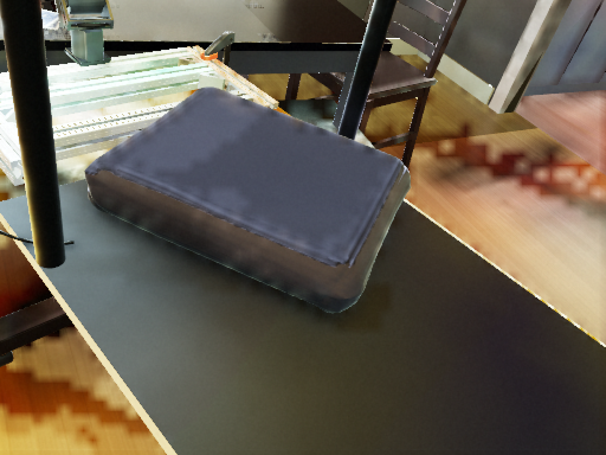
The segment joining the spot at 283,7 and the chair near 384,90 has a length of 53.9 cm.
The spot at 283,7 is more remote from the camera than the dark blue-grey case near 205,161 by 83.1 cm.
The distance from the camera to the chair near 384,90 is 199.4 cm.
